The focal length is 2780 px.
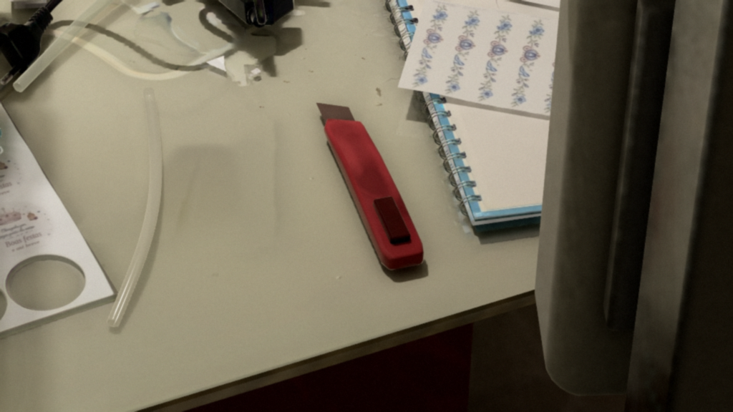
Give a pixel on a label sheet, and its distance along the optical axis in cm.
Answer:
(32, 222), 163.1 cm

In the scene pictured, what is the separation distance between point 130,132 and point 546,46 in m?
0.266

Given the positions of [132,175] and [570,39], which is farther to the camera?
[132,175]

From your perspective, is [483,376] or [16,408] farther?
[483,376]

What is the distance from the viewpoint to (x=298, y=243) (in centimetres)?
162.7

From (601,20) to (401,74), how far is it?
412 millimetres

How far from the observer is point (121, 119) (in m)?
1.702

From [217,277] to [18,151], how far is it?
16.1cm

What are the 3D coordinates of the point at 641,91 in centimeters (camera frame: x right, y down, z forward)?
(13.3, -5.5, 134.0)

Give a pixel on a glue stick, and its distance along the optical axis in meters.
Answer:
(152, 134), 1.680 meters

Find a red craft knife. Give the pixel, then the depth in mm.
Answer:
(352, 149), 1668 mm

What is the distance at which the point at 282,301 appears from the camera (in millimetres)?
1592

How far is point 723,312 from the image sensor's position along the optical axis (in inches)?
50.33

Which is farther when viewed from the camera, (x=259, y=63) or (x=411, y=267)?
(x=259, y=63)

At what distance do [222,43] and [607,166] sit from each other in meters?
0.426

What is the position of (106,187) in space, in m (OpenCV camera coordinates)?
(-0.155, -0.011, 1.658)

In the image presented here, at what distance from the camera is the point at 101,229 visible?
1632 millimetres

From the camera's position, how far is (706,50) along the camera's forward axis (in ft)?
3.926

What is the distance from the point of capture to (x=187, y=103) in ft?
5.625

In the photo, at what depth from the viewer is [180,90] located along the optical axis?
5.654ft
